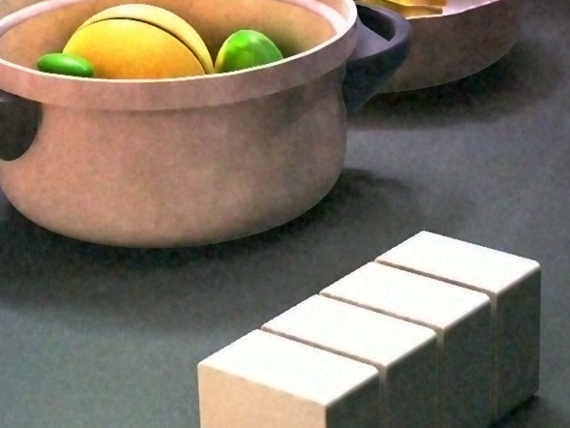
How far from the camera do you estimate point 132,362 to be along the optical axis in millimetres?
559

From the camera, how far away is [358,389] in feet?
1.530

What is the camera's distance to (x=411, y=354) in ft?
1.578

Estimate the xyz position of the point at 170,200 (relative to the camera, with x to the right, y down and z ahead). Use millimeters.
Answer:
(-32, -4, 605)

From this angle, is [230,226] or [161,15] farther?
[161,15]

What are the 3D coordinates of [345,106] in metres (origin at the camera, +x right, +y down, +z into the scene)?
(0.018, -0.032, 0.642)

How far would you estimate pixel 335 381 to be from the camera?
1.530 feet

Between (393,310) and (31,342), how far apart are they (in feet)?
0.391

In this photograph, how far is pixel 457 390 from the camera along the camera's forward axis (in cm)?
50.1

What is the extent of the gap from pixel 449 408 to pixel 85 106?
0.499ft

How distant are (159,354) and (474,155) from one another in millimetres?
164

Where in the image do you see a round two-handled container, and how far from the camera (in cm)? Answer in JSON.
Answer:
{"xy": [44, 151], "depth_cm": 61.1}

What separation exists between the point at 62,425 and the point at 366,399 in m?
0.094

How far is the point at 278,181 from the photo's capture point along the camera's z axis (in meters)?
0.615

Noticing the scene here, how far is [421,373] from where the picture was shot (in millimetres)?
486

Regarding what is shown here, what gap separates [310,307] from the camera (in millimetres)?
501

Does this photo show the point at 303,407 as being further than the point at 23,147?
No

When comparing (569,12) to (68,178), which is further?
(569,12)
